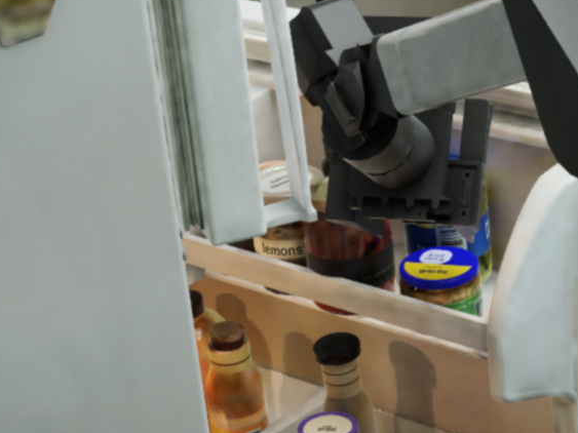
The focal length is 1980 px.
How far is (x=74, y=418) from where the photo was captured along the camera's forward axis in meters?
1.344

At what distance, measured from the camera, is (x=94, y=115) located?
1263mm

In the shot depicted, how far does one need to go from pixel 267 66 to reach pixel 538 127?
0.296 metres

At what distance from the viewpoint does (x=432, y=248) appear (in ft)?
5.357

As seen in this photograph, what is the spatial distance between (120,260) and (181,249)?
0.137 ft

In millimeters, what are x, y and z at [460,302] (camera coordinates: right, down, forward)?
(138, 69, 1588)

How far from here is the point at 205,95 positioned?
1279 millimetres

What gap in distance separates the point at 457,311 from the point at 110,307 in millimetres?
347

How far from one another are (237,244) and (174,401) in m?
0.376

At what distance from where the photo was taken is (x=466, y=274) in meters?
1.585

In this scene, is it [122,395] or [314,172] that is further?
[314,172]

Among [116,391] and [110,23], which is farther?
[116,391]

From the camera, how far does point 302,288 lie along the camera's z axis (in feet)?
5.448

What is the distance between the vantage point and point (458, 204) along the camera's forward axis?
4.919ft

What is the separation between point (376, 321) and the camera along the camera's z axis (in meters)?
1.646

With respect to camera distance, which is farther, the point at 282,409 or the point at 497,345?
the point at 282,409

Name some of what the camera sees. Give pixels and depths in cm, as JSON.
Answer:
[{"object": "orange bottle", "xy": [225, 375], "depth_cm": 182.4}]

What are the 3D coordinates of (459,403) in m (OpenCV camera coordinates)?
(0.155, 0.170, 1.800)
